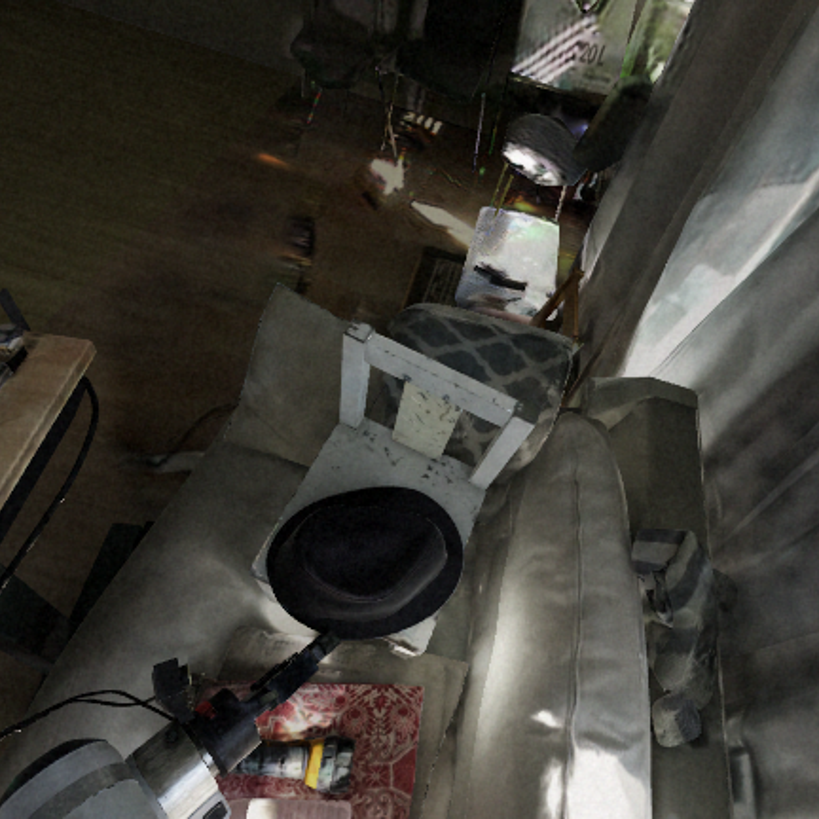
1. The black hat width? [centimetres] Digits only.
27.0
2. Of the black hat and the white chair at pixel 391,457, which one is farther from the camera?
white chair
